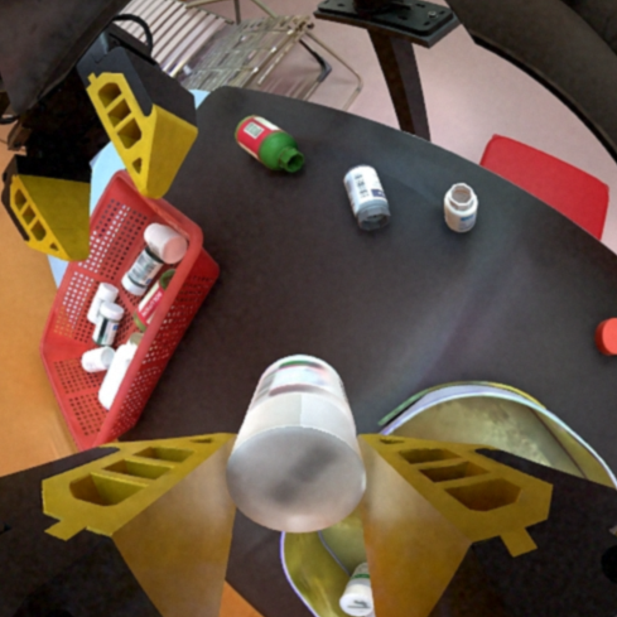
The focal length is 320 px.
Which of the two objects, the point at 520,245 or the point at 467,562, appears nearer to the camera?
the point at 467,562

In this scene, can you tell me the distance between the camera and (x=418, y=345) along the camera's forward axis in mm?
240

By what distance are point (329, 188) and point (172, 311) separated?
18.8cm

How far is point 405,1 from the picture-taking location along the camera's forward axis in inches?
10.74

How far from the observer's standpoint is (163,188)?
129 mm

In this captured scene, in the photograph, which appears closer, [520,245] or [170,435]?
[520,245]

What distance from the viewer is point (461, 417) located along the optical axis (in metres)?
0.213

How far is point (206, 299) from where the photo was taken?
33.3cm

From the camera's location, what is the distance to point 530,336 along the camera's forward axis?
0.669 feet

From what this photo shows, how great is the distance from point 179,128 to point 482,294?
9.01 inches

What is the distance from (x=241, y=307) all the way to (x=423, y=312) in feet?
0.560

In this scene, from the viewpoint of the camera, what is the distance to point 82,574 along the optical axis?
0.017 metres

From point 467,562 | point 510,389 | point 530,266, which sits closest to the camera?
point 467,562

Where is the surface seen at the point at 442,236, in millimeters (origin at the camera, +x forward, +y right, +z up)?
(244, 109, 59)

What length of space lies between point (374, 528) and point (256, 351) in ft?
0.803

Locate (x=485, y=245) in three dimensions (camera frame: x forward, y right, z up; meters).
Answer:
(0.228, 0.141, 0.051)

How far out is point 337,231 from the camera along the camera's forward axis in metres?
0.283
